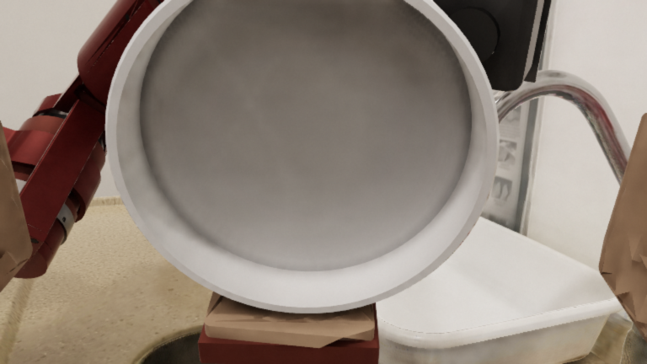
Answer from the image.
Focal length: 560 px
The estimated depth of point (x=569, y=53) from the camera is 550 mm.
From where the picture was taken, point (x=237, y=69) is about 65 mm away.
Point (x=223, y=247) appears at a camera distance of 77 mm.
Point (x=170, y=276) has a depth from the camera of 639 mm.
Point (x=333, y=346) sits 72 mm from the camera.
